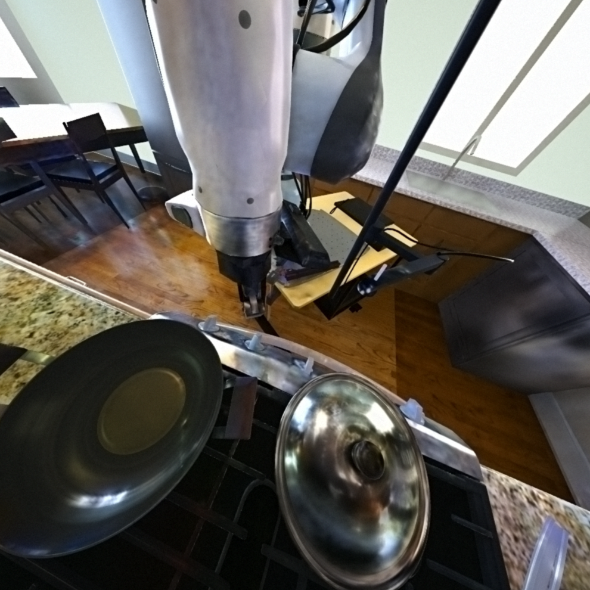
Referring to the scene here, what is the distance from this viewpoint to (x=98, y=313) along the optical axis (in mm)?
426

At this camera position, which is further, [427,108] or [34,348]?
[34,348]

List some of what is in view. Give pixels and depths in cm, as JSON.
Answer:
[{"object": "pan lid", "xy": [324, 489], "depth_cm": 26.6}, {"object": "stove knob", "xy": [415, 415], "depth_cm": 39.8}, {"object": "dark grey pan", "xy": [132, 449], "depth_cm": 27.7}, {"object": "stove grate", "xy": [162, 554], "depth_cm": 23.0}]

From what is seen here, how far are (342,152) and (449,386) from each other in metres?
1.93

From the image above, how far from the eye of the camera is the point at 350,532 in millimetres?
250

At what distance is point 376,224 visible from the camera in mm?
478

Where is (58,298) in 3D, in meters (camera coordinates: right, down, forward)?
(-0.568, 0.008, 0.431)

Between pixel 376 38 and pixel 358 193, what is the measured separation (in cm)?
148.1

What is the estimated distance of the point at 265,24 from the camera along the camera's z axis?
9.0cm

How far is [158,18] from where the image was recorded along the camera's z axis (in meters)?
0.09

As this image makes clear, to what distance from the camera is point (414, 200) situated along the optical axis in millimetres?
1364

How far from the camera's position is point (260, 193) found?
0.15 m

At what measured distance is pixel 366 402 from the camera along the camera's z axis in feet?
1.15

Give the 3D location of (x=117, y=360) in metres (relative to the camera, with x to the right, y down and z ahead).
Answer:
(-0.324, 0.120, 0.331)

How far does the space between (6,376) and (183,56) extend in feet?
1.96

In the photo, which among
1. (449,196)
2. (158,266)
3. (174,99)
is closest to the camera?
(174,99)

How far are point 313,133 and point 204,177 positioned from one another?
0.368ft

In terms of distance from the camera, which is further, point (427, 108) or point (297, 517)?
point (427, 108)
